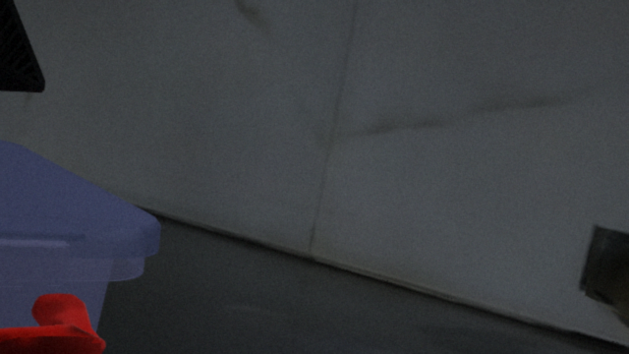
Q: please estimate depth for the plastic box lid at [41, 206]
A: 23.9 centimetres
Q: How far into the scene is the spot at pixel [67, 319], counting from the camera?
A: 21.2 centimetres
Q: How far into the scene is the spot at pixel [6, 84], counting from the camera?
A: 17.7 centimetres
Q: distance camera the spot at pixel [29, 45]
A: 17.6 centimetres
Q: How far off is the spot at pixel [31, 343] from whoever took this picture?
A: 18.9 centimetres
